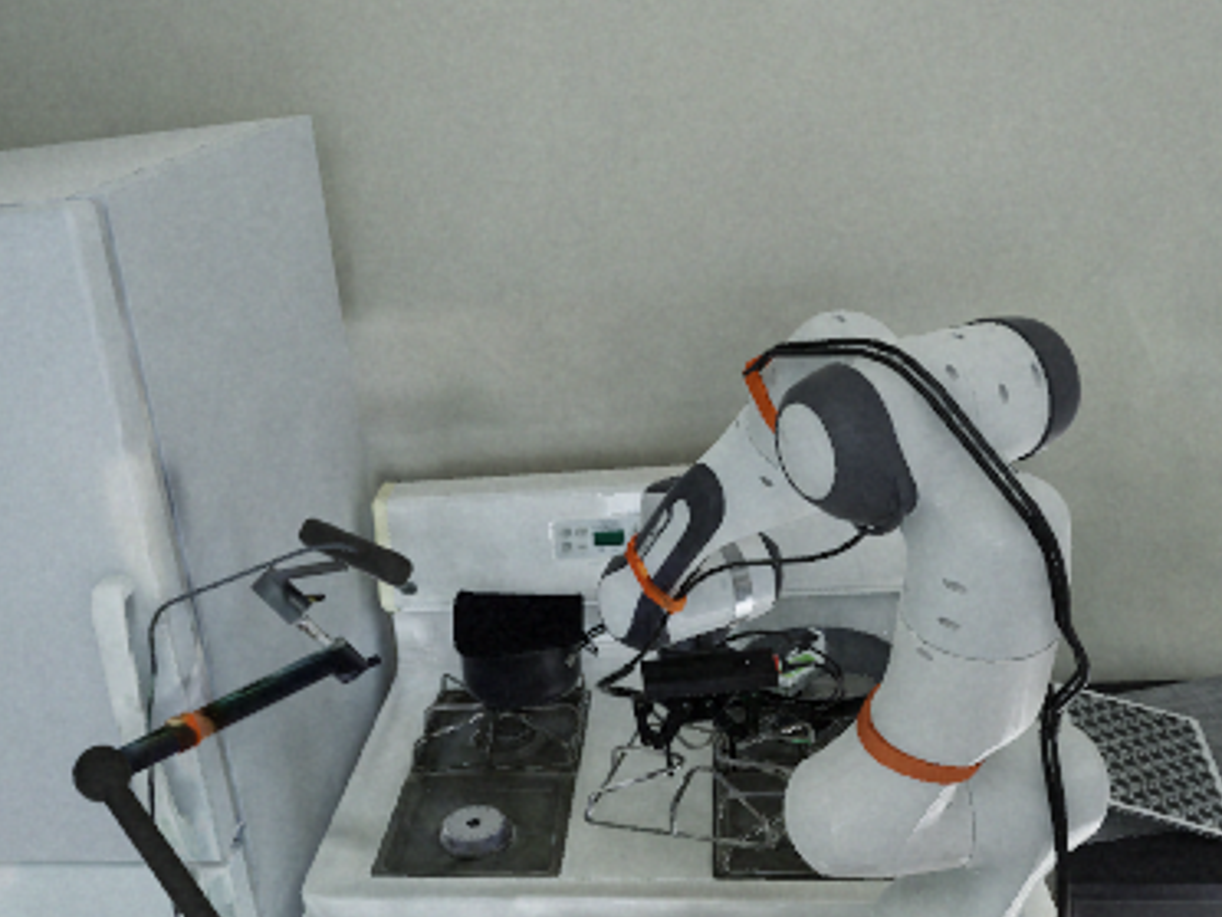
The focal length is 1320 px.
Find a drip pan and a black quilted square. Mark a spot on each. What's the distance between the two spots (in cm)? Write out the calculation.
Drip pan: pixel (546, 806), depth ~ 164.9 cm
Black quilted square: pixel (474, 629), depth ~ 176.3 cm
Difference in the image plane ~ 23.7 cm
Depth difference = 176.3 - 164.9 = 11.4 cm
Distance = sqrt(difference in the image plane**2 + depth difference**2) = sqrt(23.7**2 + 11.4**2) = 26.3 cm
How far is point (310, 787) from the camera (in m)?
1.655
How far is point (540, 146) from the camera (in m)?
1.850
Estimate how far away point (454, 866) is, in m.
1.563
